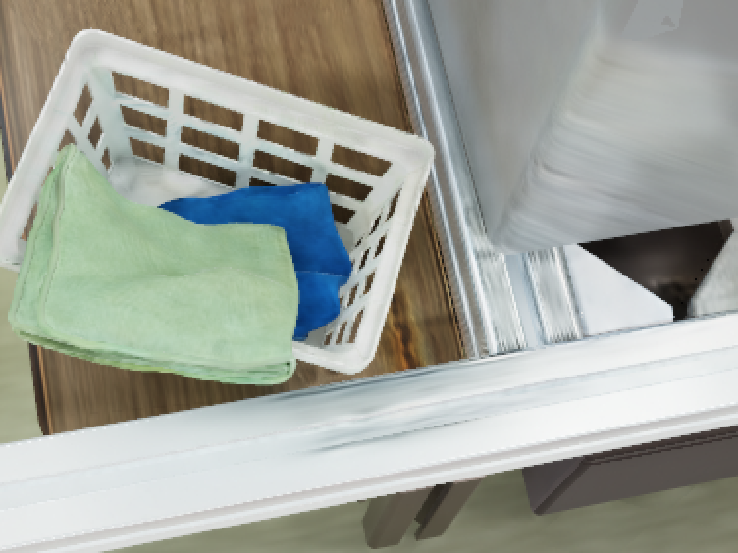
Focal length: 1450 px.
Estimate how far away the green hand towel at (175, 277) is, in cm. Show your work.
Physical size ≈ 10.1 cm
Endpoints: (27, 237), (298, 311)
Size in pixels = sqrt((298 - 27)^2 + (311 - 237)^2) = 281 px
Distance = focal length * physical size / size in pixels = 1450 * 10.1 / 281 = 52.1 cm
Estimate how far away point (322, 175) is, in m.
0.589
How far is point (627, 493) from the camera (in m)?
0.712
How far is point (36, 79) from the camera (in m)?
0.618
